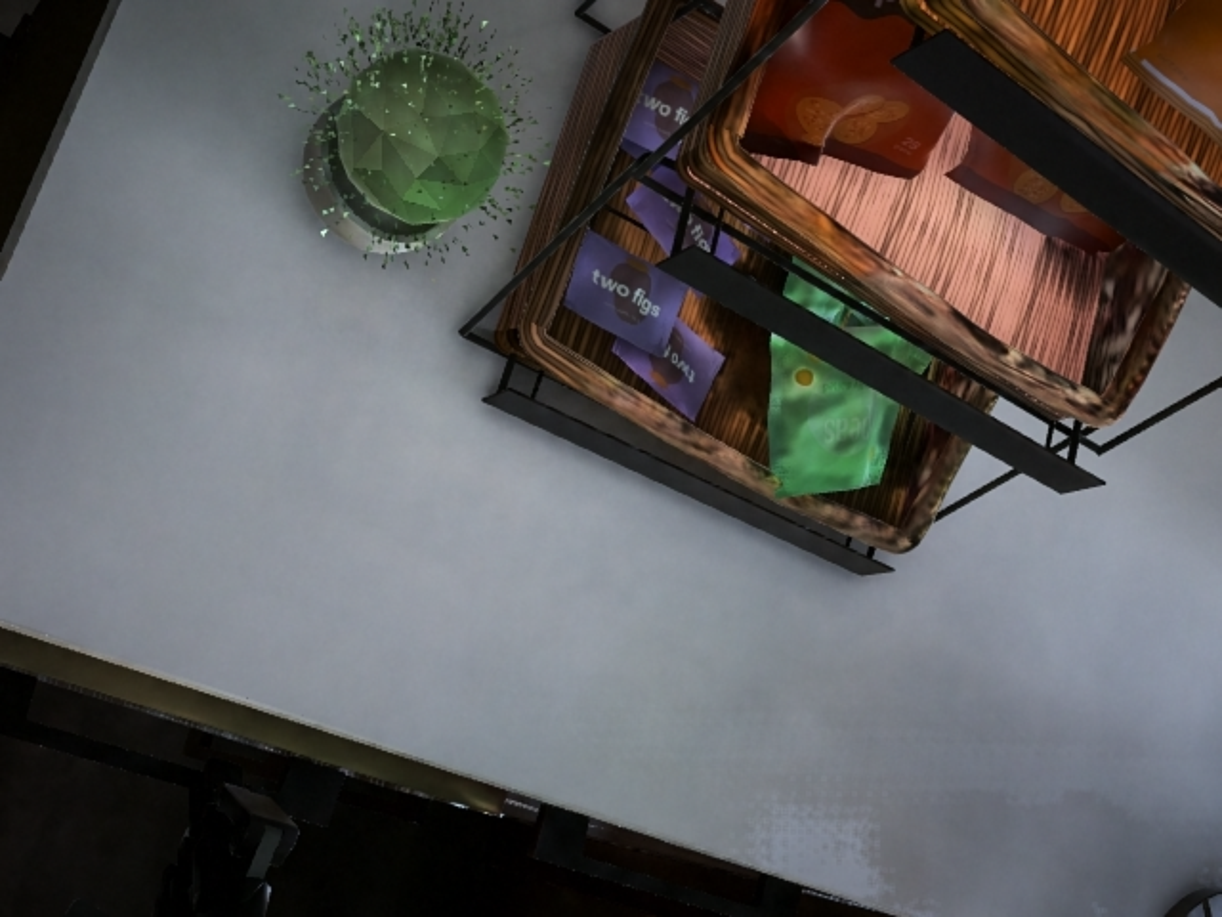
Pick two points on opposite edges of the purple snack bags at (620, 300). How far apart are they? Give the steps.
Real size ≈ 4.6 cm
Edge pixels: (605, 330), (643, 259)
Apparent size = √((643 − 605)² + (330 − 259)²) = 81 px
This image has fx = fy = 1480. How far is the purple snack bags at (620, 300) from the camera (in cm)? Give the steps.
Depth = focal length × real size ÷ apparent size = 1480 × 4.6 ÷ 81 = 84.0 cm
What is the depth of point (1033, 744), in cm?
101.9
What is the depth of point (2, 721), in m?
0.77
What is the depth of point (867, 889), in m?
0.93
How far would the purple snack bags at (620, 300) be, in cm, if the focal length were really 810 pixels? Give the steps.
Depth = focal length × real size ÷ apparent size = 810 × 4.6 ÷ 81 = 46.0 cm
